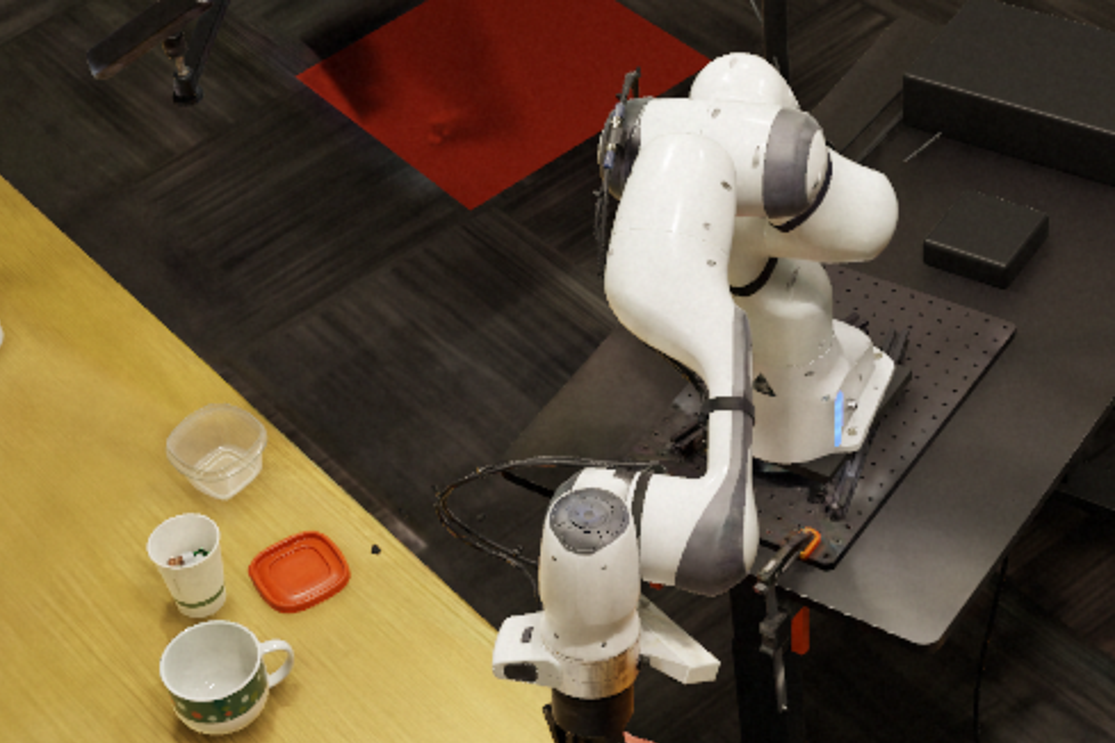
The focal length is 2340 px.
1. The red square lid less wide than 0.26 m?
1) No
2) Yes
2
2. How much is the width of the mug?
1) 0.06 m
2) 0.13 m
2
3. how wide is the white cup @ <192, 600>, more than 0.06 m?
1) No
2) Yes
2
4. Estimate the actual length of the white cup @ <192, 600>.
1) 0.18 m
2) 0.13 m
2
